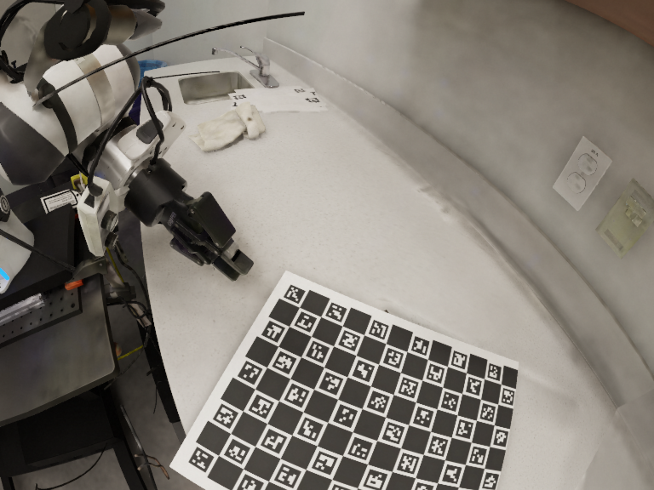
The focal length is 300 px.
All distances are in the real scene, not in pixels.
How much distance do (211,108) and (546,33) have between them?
0.874 m

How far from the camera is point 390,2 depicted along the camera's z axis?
57.4cm

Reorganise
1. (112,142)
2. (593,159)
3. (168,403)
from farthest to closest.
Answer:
(168,403) → (593,159) → (112,142)

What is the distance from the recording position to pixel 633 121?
0.805 ft

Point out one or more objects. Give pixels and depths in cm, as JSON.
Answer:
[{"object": "white paper sheets", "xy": [258, 96], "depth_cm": 89.4}, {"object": "cream towel", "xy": [220, 126], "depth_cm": 68.2}]

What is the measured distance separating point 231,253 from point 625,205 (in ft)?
1.899

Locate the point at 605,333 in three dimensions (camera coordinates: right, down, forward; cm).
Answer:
(49.6, 15.7, 35.0)

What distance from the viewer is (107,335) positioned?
362 millimetres

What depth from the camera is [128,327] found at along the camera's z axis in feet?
3.737

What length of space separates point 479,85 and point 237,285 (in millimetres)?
575

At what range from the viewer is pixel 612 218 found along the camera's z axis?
0.321 metres

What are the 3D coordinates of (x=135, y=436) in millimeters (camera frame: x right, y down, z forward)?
(-419, 421, 464)

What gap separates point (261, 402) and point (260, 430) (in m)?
0.032

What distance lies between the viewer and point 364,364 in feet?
1.116

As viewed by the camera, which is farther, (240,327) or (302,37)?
(302,37)

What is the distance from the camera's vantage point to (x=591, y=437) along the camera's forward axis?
0.284 meters

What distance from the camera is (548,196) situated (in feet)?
1.406

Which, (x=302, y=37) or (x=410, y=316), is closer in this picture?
(x=410, y=316)
